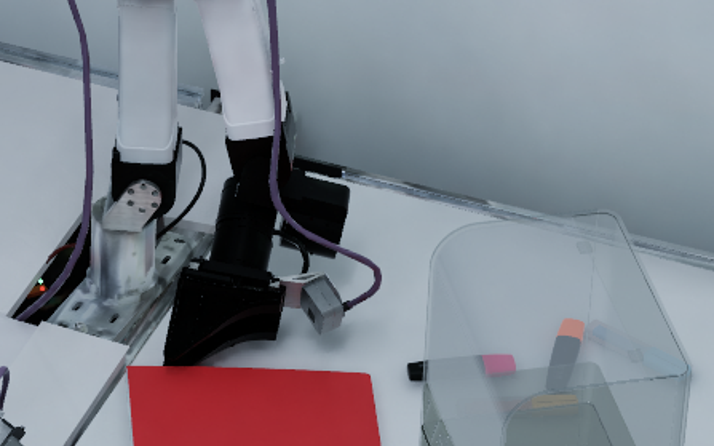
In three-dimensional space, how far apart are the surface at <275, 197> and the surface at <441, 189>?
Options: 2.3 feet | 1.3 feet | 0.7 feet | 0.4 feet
1.3 feet
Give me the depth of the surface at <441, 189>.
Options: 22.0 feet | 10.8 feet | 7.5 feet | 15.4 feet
15.4 feet
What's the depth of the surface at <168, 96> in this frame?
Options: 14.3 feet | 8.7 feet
14.3 feet
